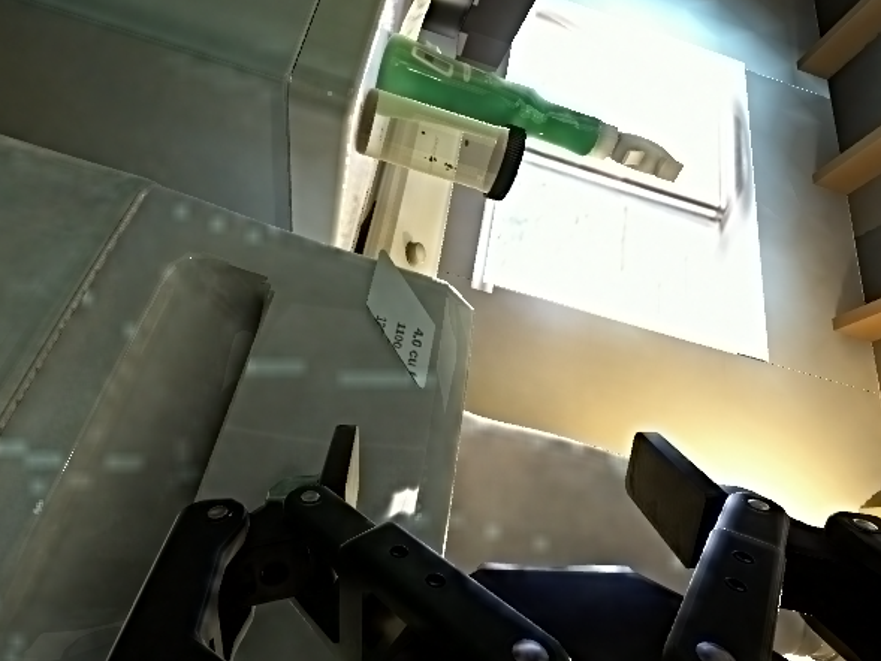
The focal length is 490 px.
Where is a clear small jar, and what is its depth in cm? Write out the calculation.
Position in the image: (389, 117)
Opposite edges: (359, 118), (501, 162)
Size in pixels = sqrt((501 - 359)^2 + (162 - 118)^2) = 149 px
Actual size ≈ 9.5 cm
Depth = focal length * actual size / size in pixels = 490 * 9.5 / 149 = 31.2 cm
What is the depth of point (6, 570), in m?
0.142
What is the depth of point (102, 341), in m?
0.175
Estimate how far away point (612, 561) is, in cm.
25.9
